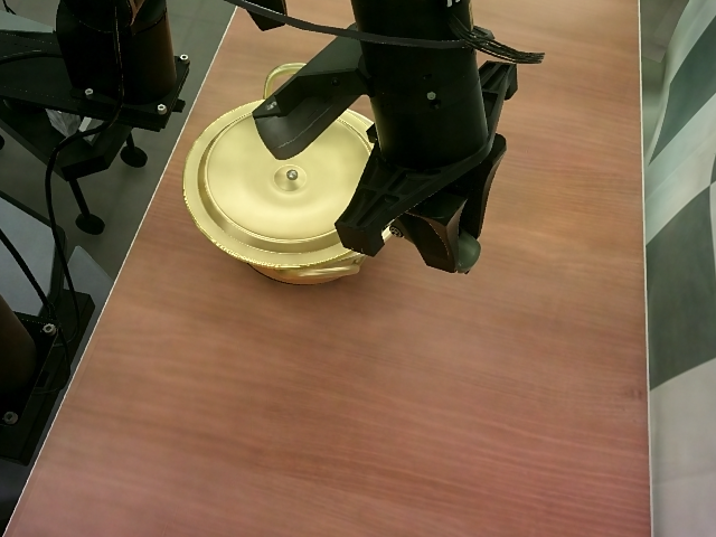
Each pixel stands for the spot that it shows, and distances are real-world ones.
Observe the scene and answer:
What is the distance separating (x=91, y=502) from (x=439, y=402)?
10.45 inches

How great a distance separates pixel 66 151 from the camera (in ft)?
3.801

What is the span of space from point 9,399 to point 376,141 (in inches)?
12.69

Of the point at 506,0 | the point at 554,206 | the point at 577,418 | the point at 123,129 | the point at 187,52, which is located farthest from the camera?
the point at 187,52

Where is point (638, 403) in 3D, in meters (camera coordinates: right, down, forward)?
(0.226, 0.109, 0.546)

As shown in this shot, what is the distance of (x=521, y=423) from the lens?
525 millimetres

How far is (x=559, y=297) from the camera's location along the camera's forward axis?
1.927ft

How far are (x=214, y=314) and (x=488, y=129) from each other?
0.277m

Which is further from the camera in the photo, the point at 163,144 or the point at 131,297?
the point at 163,144

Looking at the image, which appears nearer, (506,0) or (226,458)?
(226,458)

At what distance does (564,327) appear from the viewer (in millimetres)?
573

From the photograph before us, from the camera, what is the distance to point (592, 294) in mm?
593

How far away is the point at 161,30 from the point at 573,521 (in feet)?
1.700

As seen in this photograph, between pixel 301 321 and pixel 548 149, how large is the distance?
31.5 centimetres

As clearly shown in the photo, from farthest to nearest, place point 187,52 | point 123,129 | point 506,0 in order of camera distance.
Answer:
point 187,52 → point 123,129 → point 506,0

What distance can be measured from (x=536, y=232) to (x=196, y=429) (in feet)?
1.141

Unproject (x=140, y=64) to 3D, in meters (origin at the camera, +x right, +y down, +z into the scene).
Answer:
(-0.193, -0.181, 0.582)

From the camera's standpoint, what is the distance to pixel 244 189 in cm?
51.8

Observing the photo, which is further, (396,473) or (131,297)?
(131,297)

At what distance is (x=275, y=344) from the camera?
1.747 ft

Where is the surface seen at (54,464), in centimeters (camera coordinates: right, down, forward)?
(-21.6, 14.0, 46.5)

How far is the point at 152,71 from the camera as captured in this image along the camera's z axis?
59.5 cm

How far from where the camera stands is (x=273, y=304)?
55.0 centimetres
